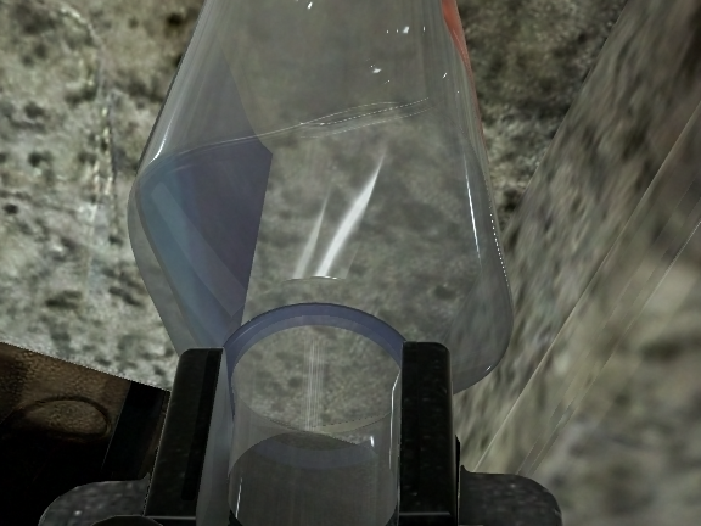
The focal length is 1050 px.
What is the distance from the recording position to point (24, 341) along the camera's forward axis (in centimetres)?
35.6

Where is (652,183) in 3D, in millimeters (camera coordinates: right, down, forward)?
(60, -16, 207)

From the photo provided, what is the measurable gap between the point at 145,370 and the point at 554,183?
0.510ft

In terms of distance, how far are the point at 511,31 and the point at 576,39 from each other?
19 mm

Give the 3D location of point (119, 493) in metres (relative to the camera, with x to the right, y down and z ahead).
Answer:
(-0.028, 0.028, 0.128)

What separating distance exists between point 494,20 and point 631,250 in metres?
0.108

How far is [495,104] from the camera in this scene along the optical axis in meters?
0.305

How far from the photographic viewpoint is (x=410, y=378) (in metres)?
0.143

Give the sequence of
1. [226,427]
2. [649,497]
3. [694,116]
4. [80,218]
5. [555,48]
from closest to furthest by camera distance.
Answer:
[226,427]
[694,116]
[649,497]
[555,48]
[80,218]

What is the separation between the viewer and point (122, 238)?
33.2 cm

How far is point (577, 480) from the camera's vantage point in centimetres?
22.9

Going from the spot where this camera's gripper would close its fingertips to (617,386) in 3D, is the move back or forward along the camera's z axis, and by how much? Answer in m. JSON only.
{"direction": "forward", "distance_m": 0.057}

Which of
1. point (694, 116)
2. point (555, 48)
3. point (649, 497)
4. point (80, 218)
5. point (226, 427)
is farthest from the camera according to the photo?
point (80, 218)

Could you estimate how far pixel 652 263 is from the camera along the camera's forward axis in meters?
0.202

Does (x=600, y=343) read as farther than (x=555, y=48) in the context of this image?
No

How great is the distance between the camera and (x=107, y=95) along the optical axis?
0.306 m

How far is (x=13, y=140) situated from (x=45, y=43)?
34 millimetres

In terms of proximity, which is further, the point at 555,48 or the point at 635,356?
the point at 555,48

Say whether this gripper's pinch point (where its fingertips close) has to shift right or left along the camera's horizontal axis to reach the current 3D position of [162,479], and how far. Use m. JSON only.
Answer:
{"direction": "left", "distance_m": 0.018}

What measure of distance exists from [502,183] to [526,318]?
2.06 inches

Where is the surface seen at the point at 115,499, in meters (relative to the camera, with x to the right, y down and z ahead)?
(-0.028, 0.029, 0.127)

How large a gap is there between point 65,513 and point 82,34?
0.652ft

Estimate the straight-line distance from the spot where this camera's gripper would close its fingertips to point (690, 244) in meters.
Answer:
0.083

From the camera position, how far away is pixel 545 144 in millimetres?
312

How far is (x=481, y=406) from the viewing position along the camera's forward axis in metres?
0.297

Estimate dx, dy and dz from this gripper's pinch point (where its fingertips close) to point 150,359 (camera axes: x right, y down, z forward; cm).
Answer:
(-6.3, 1.2, 20.1)
